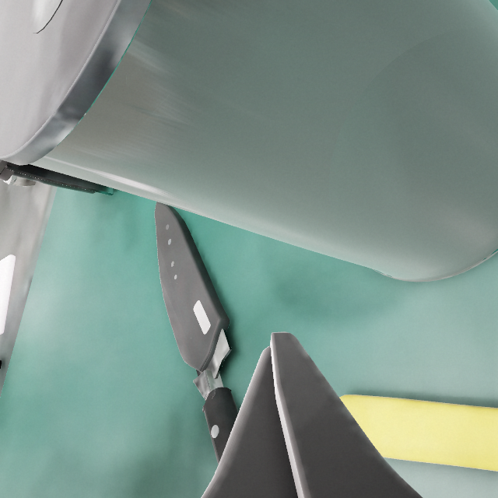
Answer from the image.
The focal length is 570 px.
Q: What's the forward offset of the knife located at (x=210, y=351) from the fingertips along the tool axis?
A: About 8.0in
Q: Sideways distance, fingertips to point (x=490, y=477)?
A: Right by 3.5in
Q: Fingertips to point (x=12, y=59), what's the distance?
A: About 5.5in
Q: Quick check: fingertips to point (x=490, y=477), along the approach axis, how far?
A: About 3.0in
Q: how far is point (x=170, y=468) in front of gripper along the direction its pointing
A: About 7.0in
